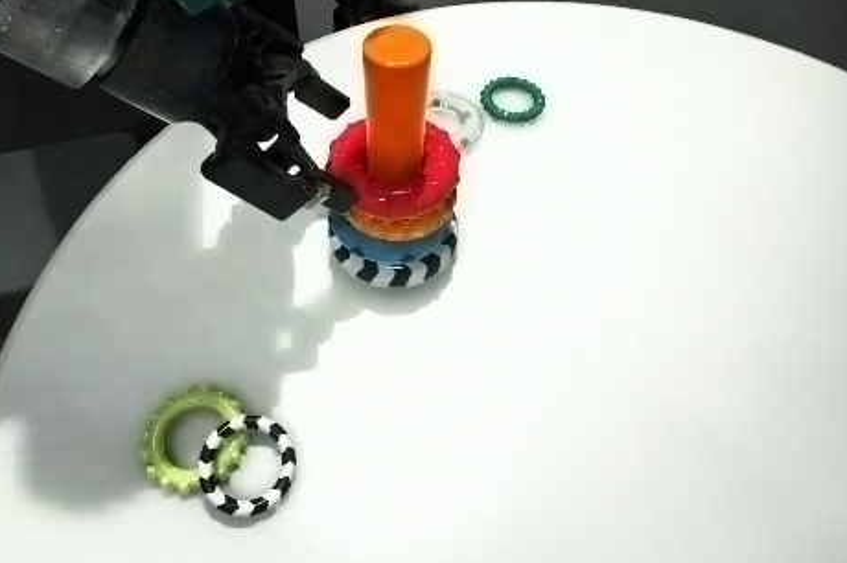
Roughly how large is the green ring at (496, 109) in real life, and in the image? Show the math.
Real size ≈ 6.2 cm
Opposite edges: (481, 99), (544, 99)
Size in the image = 544 - 481 = 63 px
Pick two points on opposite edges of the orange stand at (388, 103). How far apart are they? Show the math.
Real size ≈ 3.8 cm
Opposite edges: (364, 103), (426, 103)
Size in the image = 426 - 364 = 62 px
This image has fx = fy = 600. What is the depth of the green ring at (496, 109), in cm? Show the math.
Distance = focal length × real size / size in the image = 600 × 6.2 / 63 = 59.0 cm
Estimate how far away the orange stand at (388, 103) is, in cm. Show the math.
Distance = focal length × real size / size in the image = 600 × 3.8 / 62 = 36.8 cm
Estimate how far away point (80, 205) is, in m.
1.311
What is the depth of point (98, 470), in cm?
38.7
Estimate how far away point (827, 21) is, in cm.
168.7
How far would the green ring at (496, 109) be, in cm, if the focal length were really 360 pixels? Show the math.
Distance = focal length × real size / size in the image = 360 × 6.2 / 63 = 35.4 cm
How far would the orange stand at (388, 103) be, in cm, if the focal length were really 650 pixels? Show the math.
Distance = focal length × real size / size in the image = 650 × 3.8 / 62 = 39.8 cm
